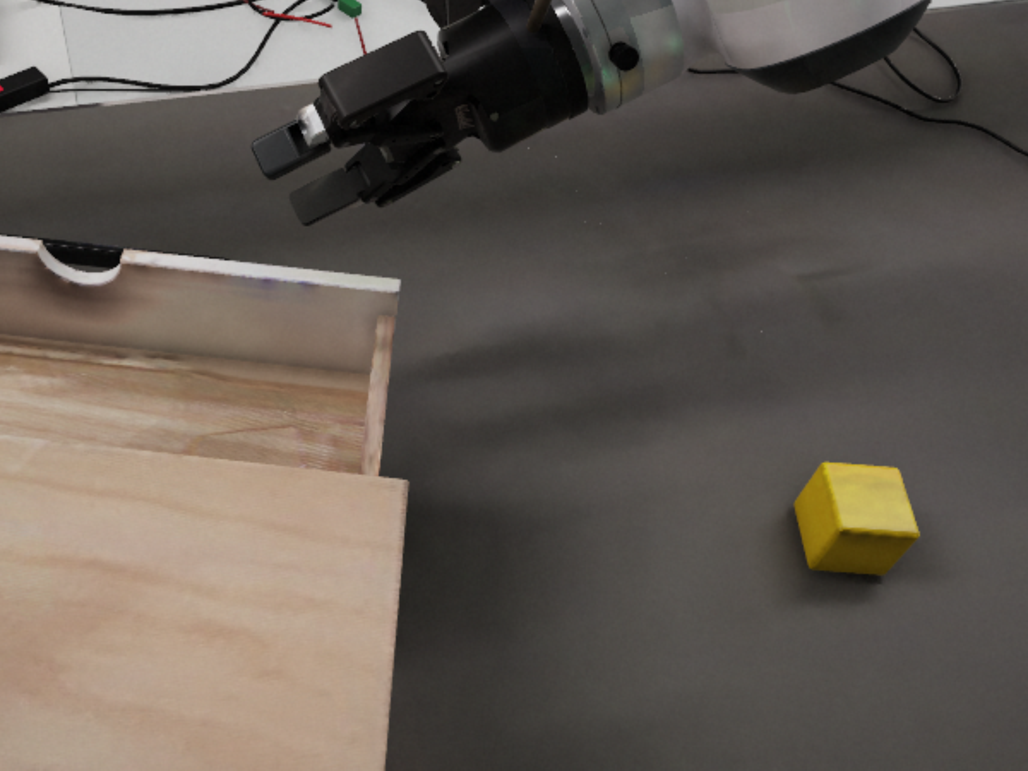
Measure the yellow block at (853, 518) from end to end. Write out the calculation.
Physical size ≈ 7.1 cm
Edges: (796, 514), (916, 523)
Size in the image = sqrt((916 - 796)^2 + (523 - 514)^2) = 120 px
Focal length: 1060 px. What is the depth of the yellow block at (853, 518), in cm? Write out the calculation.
Depth = focal length * physical size / size in the image = 1060 * 7.1 / 120 = 62.7 cm
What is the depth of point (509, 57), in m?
0.546
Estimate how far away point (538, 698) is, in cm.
60.1
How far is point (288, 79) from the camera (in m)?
0.961
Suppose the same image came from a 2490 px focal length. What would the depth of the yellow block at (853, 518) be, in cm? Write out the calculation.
Depth = focal length * physical size / size in the image = 2490 * 7.1 / 120 = 147.3 cm
